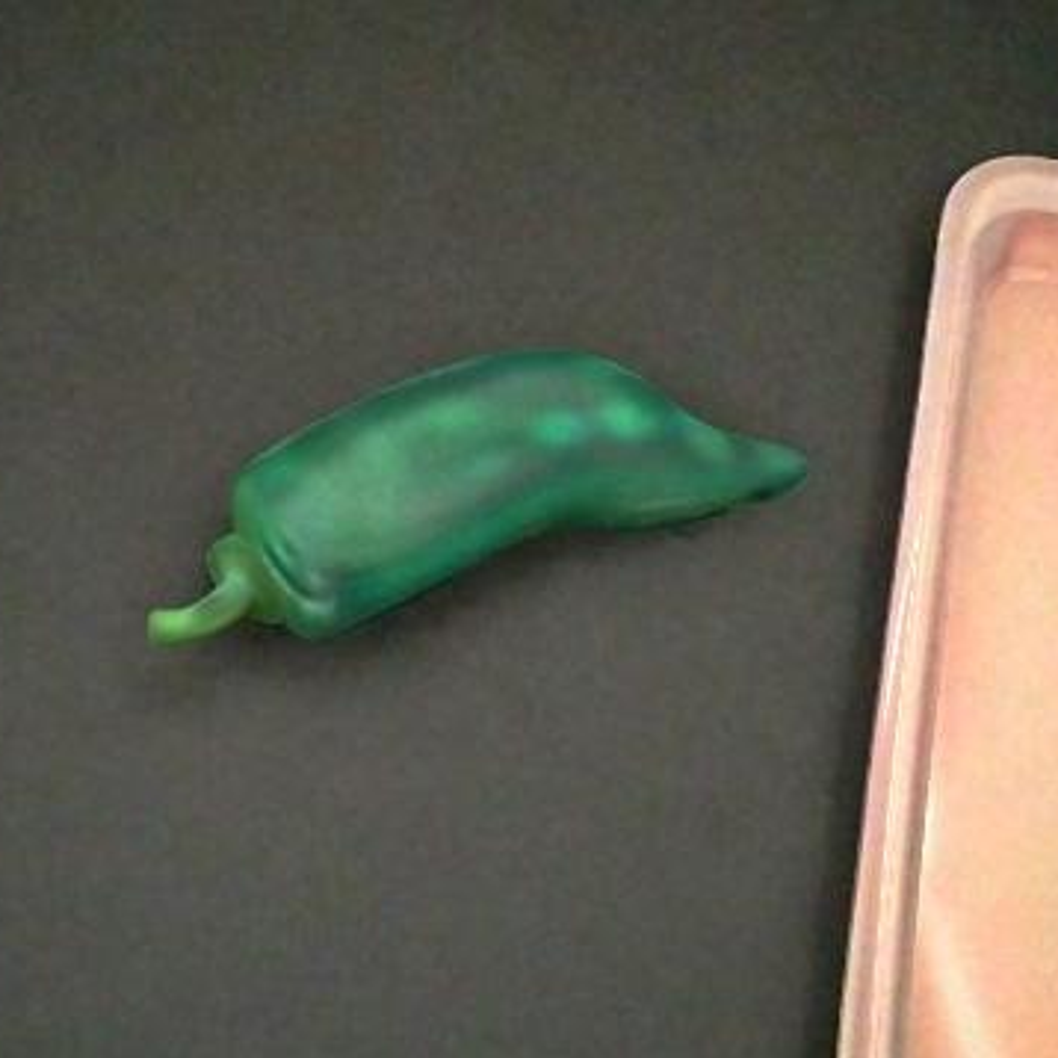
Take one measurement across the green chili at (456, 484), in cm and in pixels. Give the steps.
Physical size ≈ 3.0 cm
Edges: (423, 375), (481, 561)
Apparent size = √((481 − 423)² + (561 − 375)²) = 195 px
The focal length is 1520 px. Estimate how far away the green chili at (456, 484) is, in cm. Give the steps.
Depth = focal length × physical size ÷ apparent size = 1520 × 3.0 ÷ 195 = 23.4 cm
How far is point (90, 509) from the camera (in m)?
0.241
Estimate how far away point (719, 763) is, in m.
0.233
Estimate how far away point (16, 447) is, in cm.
24.4
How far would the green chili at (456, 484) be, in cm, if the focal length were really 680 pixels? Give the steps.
Depth = focal length × physical size ÷ apparent size = 680 × 3.0 ÷ 195 = 10.5 cm
